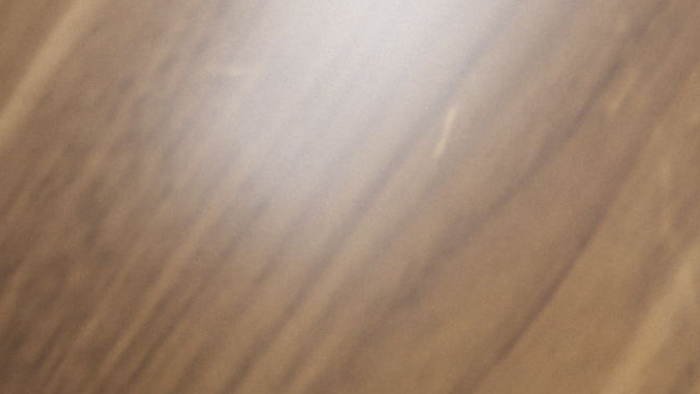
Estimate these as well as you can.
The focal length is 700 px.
What is the distance between the camera and the surface at x=456, y=195? -> around 11.4 cm
does the surface at x=244, y=65 sit further than 5.8 cm away from the lens
Reply YES or NO. -> YES
The surface at x=105, y=56 is how far from the camera? -> around 11.5 cm
Is the surface at x=361, y=161 more than 27 cm from where the picture was taken? Reply YES or NO. -> NO
